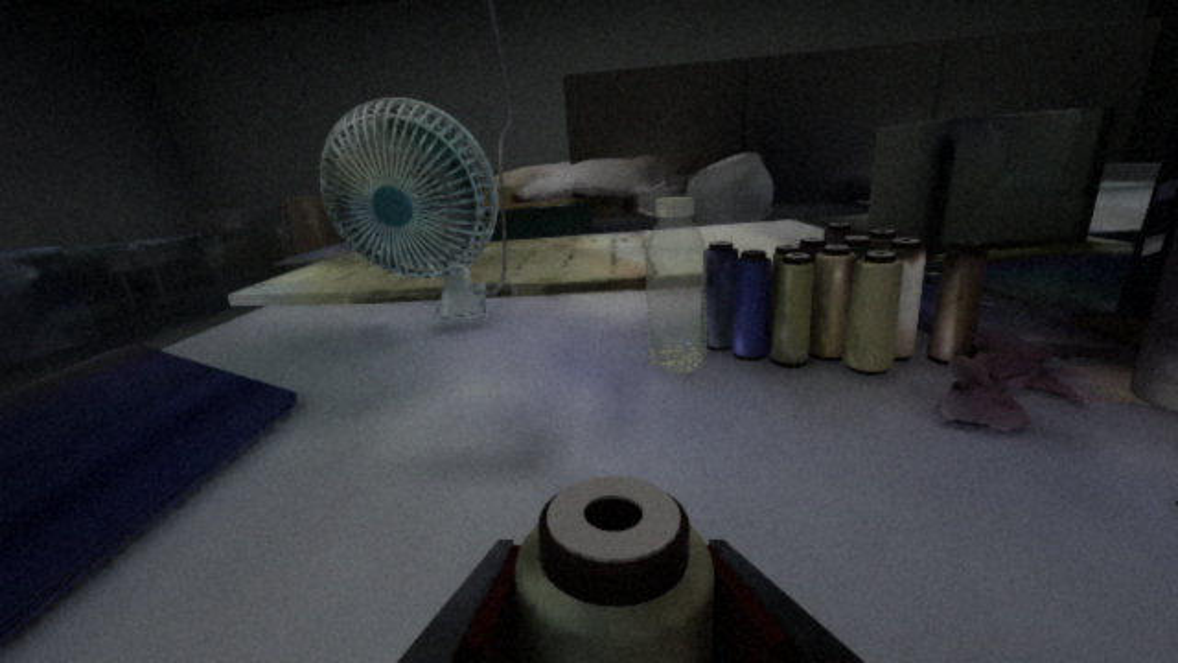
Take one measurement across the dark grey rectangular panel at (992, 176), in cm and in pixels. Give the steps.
Physical size ≈ 23.5 cm
Endpoints: (988, 116), (998, 250)
Apparent size = √((998 − 988)² + (250 − 116)²) = 134 px
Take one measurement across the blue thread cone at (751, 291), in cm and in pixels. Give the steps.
Physical size ≈ 12.4 cm
Endpoints: (749, 360), (753, 250)
Apparent size = √((753 − 749)² + (360 − 250)²) = 110 px
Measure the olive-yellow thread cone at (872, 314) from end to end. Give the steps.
Physical size ≈ 12.7 cm
Endpoints: (866, 375), (879, 250)
Apparent size = √((879 − 866)² + (375 − 250)²) = 126 px
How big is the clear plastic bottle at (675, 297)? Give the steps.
Physical size ≈ 16.7 cm
Endpoints: (675, 217), (675, 373)
Apparent size = 373 − 217 = 156 px
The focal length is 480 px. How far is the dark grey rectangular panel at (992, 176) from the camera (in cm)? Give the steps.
Depth = focal length × physical size ÷ apparent size = 480 × 23.5 ÷ 134 = 84.2 cm
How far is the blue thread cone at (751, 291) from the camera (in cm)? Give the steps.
Depth = focal length × physical size ÷ apparent size = 480 × 12.4 ÷ 110 = 54.1 cm
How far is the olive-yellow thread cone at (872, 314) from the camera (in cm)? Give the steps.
Depth = focal length × physical size ÷ apparent size = 480 × 12.7 ÷ 126 = 48.4 cm
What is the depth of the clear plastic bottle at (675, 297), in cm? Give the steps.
Depth = focal length × physical size ÷ apparent size = 480 × 16.7 ÷ 156 = 51.4 cm
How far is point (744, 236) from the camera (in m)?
1.212
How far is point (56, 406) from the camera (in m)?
0.544
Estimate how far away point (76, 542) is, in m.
0.324
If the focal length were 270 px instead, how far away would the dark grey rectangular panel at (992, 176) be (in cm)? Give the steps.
Depth = focal length × physical size ÷ apparent size = 270 × 23.5 ÷ 134 = 47.4 cm
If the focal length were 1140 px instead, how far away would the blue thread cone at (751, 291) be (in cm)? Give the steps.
Depth = focal length × physical size ÷ apparent size = 1140 × 12.4 ÷ 110 = 128.5 cm
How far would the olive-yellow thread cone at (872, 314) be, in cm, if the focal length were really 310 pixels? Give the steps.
Depth = focal length × physical size ÷ apparent size = 310 × 12.7 ÷ 126 = 31.2 cm
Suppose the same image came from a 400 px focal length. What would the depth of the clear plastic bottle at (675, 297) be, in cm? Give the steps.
Depth = focal length × physical size ÷ apparent size = 400 × 16.7 ÷ 156 = 42.8 cm
